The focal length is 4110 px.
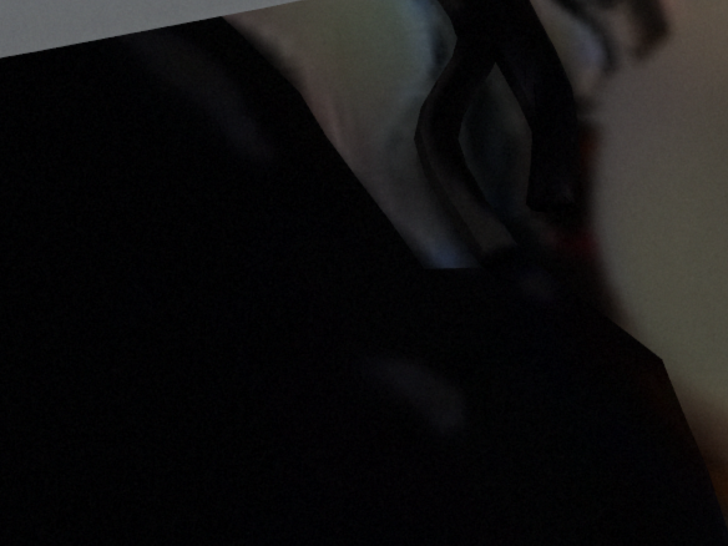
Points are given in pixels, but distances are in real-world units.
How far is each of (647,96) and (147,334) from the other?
0.235 feet

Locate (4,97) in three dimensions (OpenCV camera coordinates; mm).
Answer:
(-41, -20, 471)

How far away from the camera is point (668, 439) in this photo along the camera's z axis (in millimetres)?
442

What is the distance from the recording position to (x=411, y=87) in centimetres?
47.9

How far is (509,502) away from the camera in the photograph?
43.1 cm

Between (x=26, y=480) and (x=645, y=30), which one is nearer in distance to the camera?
(x=26, y=480)

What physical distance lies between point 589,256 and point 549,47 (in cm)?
3.0

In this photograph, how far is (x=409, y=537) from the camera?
425 millimetres

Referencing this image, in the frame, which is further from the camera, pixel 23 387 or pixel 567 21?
pixel 567 21

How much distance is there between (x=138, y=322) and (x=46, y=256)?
0.014 metres

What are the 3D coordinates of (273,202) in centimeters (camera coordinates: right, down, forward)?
(-1.0, -0.8, 46.1)

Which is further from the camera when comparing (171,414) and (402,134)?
(402,134)

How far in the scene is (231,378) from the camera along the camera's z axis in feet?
1.443

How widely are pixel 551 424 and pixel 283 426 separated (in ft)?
0.096

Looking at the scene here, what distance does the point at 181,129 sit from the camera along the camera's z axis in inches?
18.43

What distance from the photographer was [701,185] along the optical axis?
47.0cm

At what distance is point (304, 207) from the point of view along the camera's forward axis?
0.461m

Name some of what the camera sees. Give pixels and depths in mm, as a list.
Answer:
- black string [549, 107]: 471 mm
